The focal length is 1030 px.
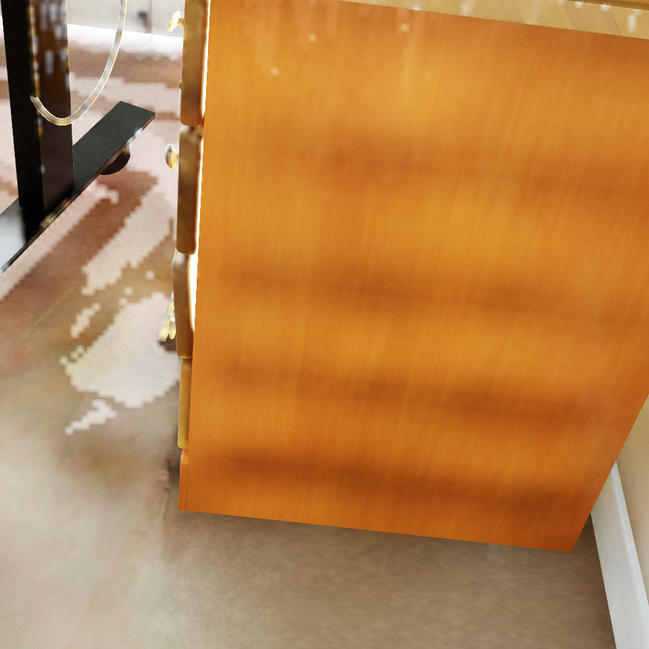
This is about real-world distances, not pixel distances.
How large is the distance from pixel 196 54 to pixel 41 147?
69.5cm

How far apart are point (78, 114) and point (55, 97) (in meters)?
0.056

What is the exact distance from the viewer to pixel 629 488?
1.360 metres

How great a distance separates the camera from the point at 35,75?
1472mm

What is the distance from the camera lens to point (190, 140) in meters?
1.001

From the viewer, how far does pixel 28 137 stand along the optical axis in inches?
60.88

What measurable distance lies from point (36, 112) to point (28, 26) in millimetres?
137

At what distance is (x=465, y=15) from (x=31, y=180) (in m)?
0.920

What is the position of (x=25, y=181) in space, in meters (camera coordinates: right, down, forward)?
(-0.467, -0.224, 1.606)

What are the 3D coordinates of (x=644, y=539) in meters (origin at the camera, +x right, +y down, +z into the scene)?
(0.398, 0.268, 1.288)

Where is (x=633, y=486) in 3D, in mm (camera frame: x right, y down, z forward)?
(401, 210, 1345)

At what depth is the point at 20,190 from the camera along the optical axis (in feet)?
5.324

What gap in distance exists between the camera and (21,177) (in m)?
1.604

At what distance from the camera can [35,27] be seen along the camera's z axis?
143.1cm

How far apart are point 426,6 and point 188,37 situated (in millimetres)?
216

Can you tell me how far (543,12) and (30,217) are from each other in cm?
100.0

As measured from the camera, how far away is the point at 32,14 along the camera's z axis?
4.633ft

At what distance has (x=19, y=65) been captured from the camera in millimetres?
1466
